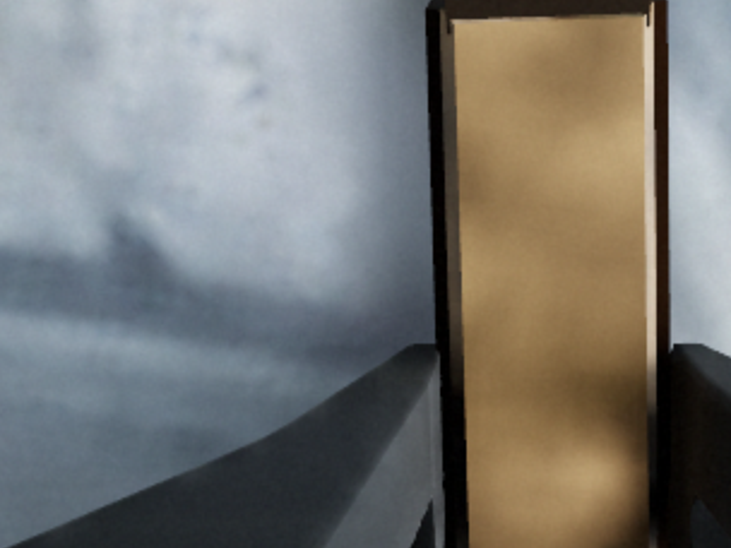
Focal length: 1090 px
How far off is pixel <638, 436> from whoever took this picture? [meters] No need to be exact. 0.09 meters
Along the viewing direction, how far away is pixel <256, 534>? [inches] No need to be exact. 2 inches
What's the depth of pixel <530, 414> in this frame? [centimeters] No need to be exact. 9 centimeters
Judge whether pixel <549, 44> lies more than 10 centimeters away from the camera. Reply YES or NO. NO
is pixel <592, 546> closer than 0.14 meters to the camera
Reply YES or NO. YES
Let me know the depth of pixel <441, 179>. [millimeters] 83 millimeters
